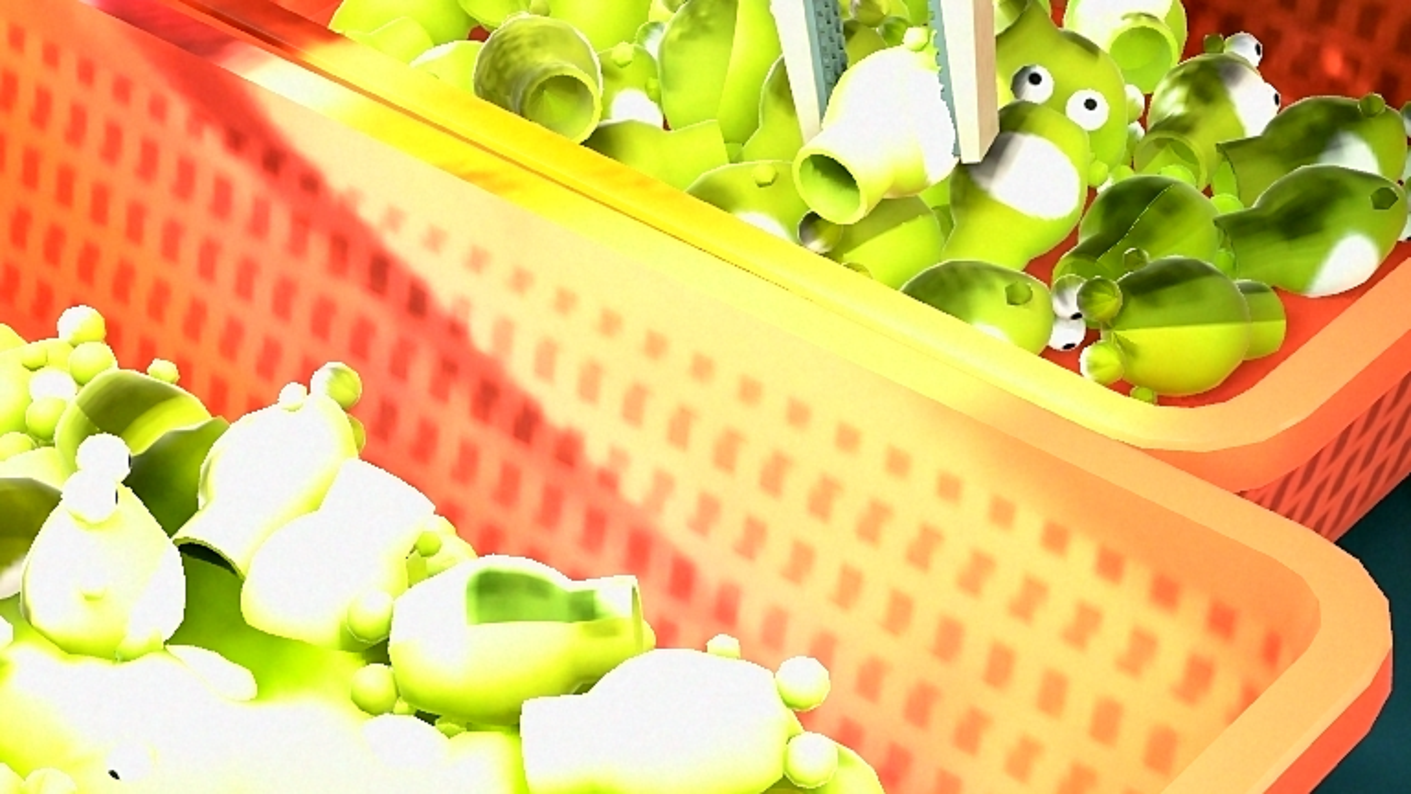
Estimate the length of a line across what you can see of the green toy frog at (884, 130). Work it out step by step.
Physical size ~ 3.8 cm
Endpoints: (797, 190), (940, 93)
Apparent size = sqrt((940 - 797)**2 + (190 - 93)**2) = 173 px
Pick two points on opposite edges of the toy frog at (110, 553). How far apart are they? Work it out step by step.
Physical size ~ 3.0 cm
Endpoints: (44, 521), (185, 590)
Apparent size = sqrt((185 - 44)**2 + (590 - 521)**2) = 157 px
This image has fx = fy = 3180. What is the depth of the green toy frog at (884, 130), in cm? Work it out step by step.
Depth = focal length * physical size / apparent size = 3180 * 3.8 / 173 = 69.8 cm
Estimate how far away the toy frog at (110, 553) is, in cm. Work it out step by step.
Depth = focal length * physical size / apparent size = 3180 * 3.0 / 157 = 60.8 cm
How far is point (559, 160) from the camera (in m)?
0.655
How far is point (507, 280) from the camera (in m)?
0.650
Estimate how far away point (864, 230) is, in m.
0.745
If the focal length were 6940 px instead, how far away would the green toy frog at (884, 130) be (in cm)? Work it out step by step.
Depth = focal length * physical size / apparent size = 6940 * 3.8 / 173 = 152.4 cm
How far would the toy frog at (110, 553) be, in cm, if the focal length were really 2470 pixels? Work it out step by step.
Depth = focal length * physical size / apparent size = 2470 * 3.0 / 157 = 47.2 cm
